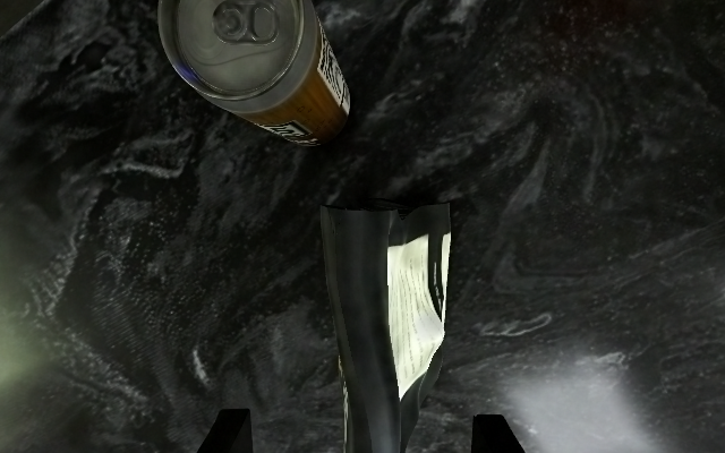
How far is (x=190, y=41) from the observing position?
0.102 meters

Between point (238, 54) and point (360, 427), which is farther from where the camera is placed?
point (238, 54)

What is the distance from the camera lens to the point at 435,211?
0.159 m

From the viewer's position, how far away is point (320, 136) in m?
0.173

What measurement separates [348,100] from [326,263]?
14.2cm

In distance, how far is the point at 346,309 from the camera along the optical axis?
0.231 ft

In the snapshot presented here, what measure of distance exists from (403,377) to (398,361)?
1.0 cm

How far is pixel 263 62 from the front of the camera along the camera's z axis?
0.100 m

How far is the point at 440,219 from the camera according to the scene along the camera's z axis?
0.163 meters

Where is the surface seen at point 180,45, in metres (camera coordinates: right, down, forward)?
(-0.069, -0.068, 0.103)

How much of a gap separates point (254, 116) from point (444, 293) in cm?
14.5

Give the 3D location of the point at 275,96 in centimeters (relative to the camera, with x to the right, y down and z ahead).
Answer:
(-3.3, -4.9, 10.4)

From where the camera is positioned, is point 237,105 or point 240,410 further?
point 237,105

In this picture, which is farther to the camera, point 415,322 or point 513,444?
point 415,322

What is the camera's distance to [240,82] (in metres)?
0.102

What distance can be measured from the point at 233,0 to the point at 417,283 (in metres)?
0.143

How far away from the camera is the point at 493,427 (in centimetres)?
6.6
